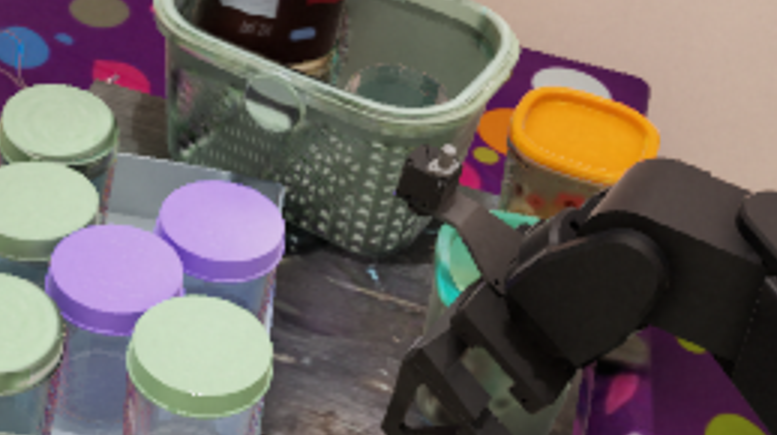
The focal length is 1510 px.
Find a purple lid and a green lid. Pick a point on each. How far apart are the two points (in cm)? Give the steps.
Purple lid: at (97, 298), depth ≈ 102.7 cm
Green lid: at (202, 349), depth ≈ 99.2 cm
Offset in the image plane ≈ 7.8 cm
Depth offset = 102.7 - 99.2 = 3.5 cm
Distance = √(offset in the image plane² + depth offset²) = √(7.8² + 3.5²) = 8.5 cm
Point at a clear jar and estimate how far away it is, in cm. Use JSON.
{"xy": [142, 427], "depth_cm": 99.4}
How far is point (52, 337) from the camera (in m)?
1.000
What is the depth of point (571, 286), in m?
0.733
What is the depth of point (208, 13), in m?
1.285
